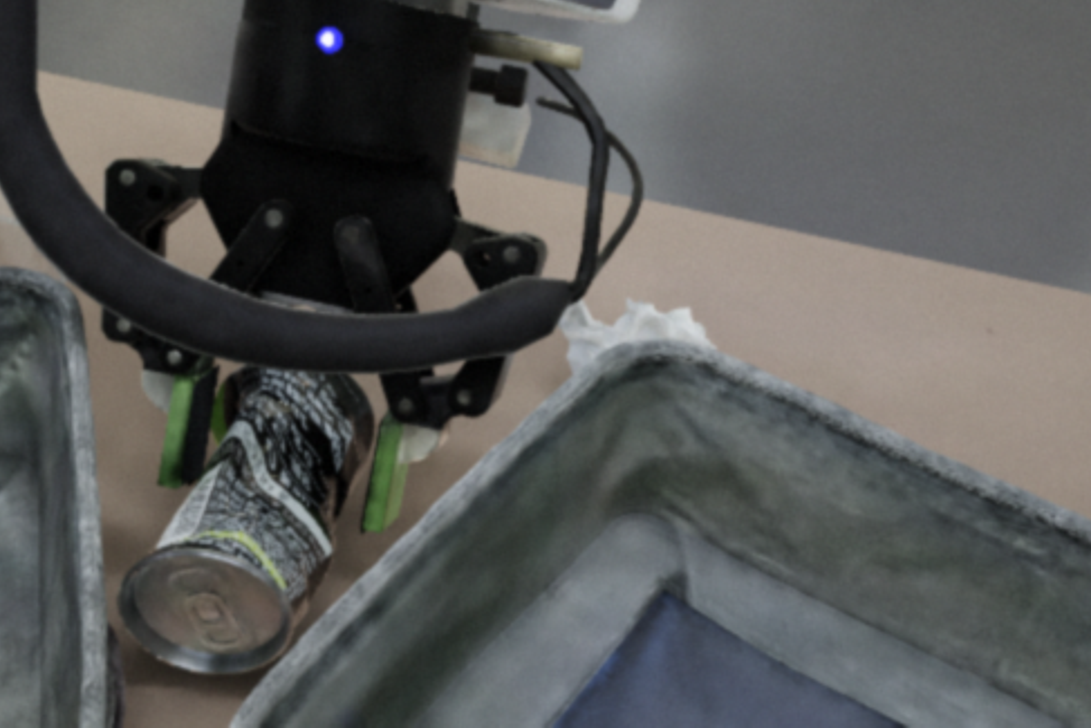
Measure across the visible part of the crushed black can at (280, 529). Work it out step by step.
True span ≈ 4.8 cm
Edge pixels: (195, 486), (333, 556)
Span in the image = sqrt((333 - 195)^2 + (556 - 486)^2) = 155 px
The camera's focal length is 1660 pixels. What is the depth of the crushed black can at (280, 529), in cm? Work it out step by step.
Depth = focal length * true span / span in the image = 1660 * 4.8 / 155 = 51.4 cm
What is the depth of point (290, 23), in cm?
49.7
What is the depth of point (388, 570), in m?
0.439
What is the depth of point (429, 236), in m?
0.526
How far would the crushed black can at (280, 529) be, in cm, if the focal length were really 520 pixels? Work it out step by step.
Depth = focal length * true span / span in the image = 520 * 4.8 / 155 = 16.1 cm
